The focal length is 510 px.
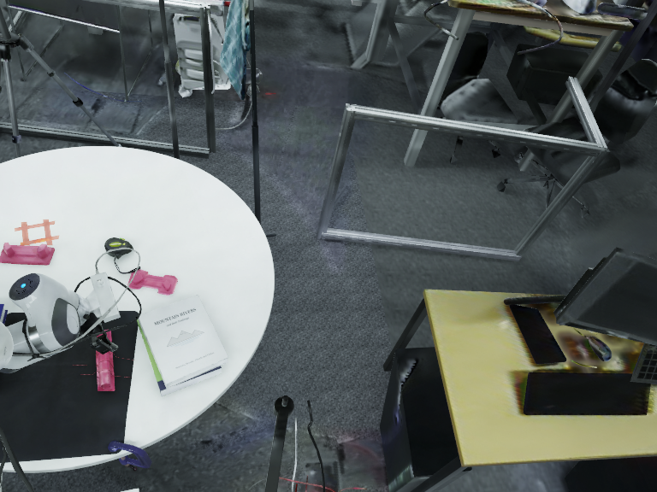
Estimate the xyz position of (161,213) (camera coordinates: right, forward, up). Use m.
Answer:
(-0.617, 1.865, 0.119)

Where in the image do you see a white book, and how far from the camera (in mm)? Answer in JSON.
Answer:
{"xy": [184, 354], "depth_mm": 1477}

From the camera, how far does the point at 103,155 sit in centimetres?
198.0

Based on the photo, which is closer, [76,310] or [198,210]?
[76,310]

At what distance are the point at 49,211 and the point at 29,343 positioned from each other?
2.760ft

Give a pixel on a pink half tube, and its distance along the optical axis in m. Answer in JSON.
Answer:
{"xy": [106, 381], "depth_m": 1.446}

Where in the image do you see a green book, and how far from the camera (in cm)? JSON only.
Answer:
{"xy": [199, 378], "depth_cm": 150.0}

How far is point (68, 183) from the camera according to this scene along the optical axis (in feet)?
6.145

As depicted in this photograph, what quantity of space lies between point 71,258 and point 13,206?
0.305 m

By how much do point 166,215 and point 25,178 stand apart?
512 millimetres

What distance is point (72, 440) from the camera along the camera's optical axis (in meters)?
1.368

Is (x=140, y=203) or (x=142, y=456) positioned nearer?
(x=142, y=456)

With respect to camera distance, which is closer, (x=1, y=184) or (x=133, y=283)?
(x=133, y=283)

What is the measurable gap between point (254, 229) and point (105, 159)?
0.640m

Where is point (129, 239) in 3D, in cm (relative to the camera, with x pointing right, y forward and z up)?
(-69.4, 177.4, 2.2)

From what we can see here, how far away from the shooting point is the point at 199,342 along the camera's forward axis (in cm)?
150.8

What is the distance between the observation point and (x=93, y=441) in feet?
4.511

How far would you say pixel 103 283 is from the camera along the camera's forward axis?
4.238 ft

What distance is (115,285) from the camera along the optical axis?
5.449 feet

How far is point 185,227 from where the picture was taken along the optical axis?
1844mm
